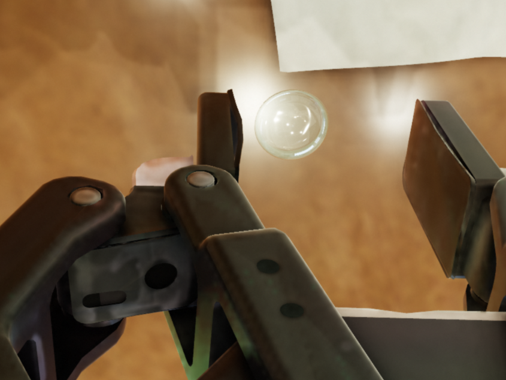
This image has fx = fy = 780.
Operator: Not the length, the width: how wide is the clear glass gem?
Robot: 0.018 m
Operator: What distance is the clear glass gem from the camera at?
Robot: 0.181 m
